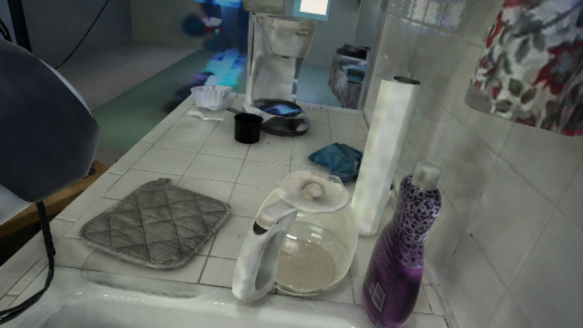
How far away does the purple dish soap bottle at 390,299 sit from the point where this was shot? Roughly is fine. 42 centimetres
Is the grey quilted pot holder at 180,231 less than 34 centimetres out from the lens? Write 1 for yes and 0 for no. 0
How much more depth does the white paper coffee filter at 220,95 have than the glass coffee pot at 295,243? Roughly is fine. 64 centimetres
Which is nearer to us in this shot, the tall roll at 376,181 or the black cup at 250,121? the tall roll
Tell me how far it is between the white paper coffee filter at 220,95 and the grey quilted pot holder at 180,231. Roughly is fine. 61 centimetres
